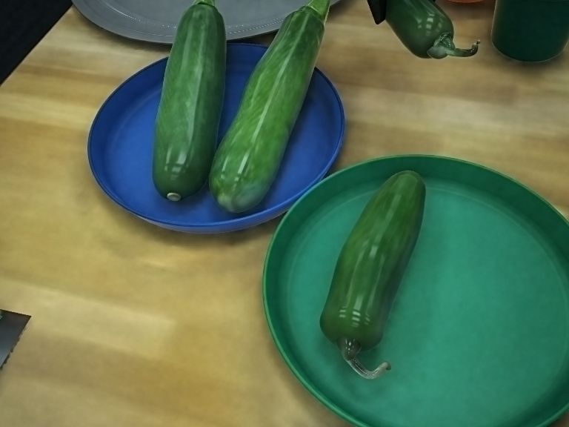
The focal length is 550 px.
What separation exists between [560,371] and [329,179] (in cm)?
17.0

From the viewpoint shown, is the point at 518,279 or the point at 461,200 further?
the point at 461,200

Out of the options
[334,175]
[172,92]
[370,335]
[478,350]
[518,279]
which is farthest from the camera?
[172,92]

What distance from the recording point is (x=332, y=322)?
0.280 m

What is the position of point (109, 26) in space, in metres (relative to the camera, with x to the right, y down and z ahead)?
(-0.159, -0.170, 0.500)

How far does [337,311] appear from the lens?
0.280 metres

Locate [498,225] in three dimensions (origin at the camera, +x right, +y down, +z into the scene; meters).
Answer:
(0.135, 0.008, 0.347)

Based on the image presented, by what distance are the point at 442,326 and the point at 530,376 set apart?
50 millimetres

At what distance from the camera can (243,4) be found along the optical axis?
0.522 metres

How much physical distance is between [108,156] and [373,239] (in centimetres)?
21.5

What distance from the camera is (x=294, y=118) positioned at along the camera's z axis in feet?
1.261

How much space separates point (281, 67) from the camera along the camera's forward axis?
383 millimetres

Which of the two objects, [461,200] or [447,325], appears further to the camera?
[461,200]

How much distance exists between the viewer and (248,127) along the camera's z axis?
0.357 meters

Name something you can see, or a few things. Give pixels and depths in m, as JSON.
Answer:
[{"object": "dark green vegetable", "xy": [435, 26], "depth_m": 0.317}, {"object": "large green zucchini", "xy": [263, 148], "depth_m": 0.353}]

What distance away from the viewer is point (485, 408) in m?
0.280

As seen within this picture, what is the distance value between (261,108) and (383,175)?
0.093m

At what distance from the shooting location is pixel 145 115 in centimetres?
43.6
